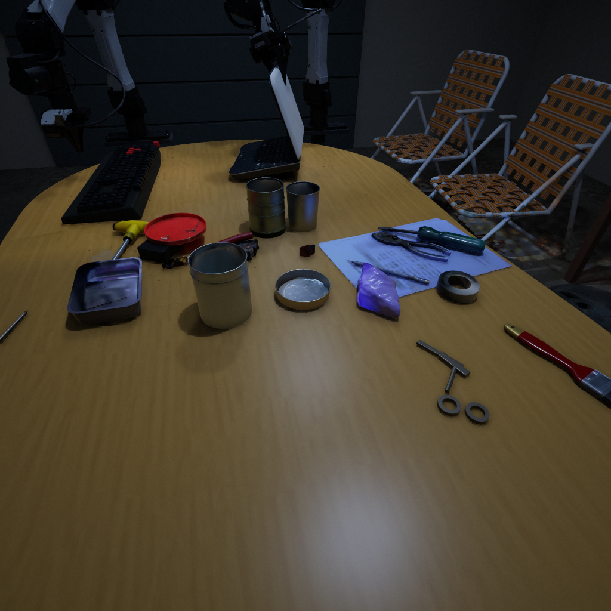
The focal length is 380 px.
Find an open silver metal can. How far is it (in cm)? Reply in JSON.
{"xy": [222, 270], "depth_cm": 60.3}
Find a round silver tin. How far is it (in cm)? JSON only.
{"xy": [293, 289], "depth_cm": 65.2}
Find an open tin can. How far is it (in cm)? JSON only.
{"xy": [272, 196], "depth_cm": 73.5}
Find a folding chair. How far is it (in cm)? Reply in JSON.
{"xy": [553, 136], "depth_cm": 182.0}
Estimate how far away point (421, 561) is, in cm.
34.3
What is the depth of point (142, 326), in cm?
57.9
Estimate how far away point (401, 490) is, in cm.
39.2
